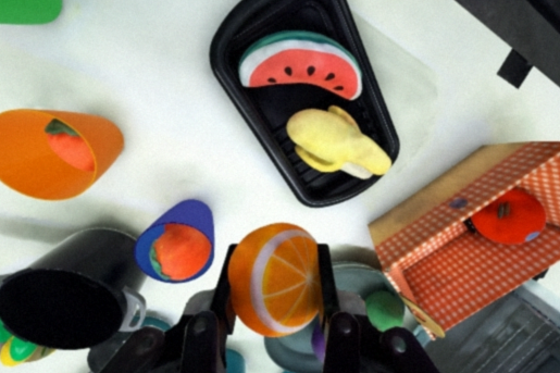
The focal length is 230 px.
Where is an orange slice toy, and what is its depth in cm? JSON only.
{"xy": [284, 258], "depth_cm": 10.6}
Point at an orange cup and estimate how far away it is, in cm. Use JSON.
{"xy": [21, 143], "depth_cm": 20.5}
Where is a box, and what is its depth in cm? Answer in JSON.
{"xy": [403, 243], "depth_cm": 29.0}
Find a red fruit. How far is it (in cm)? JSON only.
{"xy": [185, 253], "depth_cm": 22.0}
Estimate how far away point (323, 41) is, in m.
0.222
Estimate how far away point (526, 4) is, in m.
1.074
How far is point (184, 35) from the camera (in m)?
0.242
